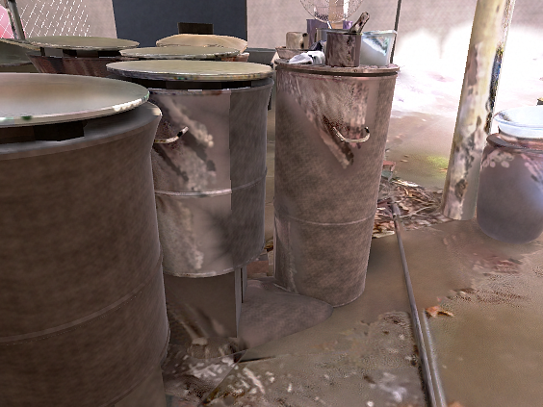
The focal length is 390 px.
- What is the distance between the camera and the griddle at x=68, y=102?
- 524 mm
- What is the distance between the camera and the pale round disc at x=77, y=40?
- 1569 mm
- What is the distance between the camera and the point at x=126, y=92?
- 619 mm
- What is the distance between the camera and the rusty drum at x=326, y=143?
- 1102 mm
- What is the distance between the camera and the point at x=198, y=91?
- 828 mm
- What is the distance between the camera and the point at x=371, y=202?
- 1243 mm
